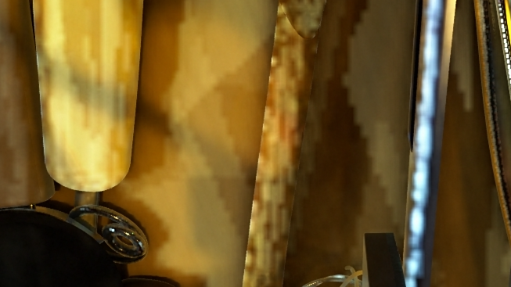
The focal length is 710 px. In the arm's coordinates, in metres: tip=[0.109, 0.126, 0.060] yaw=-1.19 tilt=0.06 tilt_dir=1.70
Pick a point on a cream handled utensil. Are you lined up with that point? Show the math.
Cream handled utensil: pixel (71, 8)
Going straight down, the gripper lands at: (431, 208)
Error right in the picture ≈ -0.107 m
Error up in the picture ≈ 0.056 m
Picture right, in the arm's axes = (cos(yaw), sin(yaw)) = (cos(-1.19), sin(-1.19)) = (0.372, -0.928)
Picture up, in the arm's axes = (-sin(yaw), cos(yaw)) = (0.928, 0.372)
Move = error right · picture right + error up · picture up = -0.107 · (0.372, -0.928) + 0.056 · (0.928, 0.372) = (0.012, 0.120) m
Goal = tip + move = (0.109, 0.126) + (0.012, 0.120) = (0.121, 0.246) m
Length of the move = √(0.012² + 0.120²) = 0.121 m
Lined up (within 0.02 m)? 0.121 ≥ 0.02, so no
